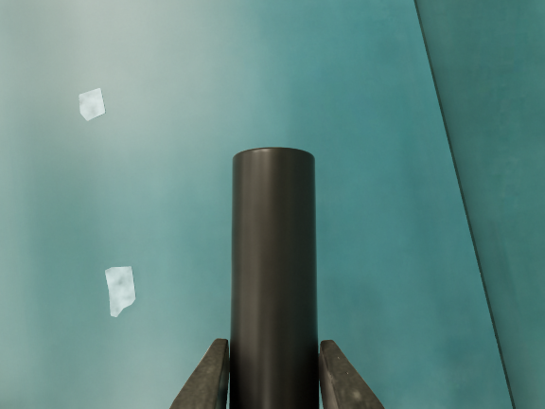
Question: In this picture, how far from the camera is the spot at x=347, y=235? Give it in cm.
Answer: Approximately 17.8 cm.

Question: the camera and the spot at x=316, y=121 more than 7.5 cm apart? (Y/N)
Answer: Y

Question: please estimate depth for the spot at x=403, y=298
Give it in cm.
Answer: Approximately 17.5 cm.

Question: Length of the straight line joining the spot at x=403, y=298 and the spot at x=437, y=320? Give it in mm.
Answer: I'd say 16 mm.

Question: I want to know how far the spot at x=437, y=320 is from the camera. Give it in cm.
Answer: Close to 17.4 cm.

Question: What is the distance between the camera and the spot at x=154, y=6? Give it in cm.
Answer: Roughly 19.0 cm.

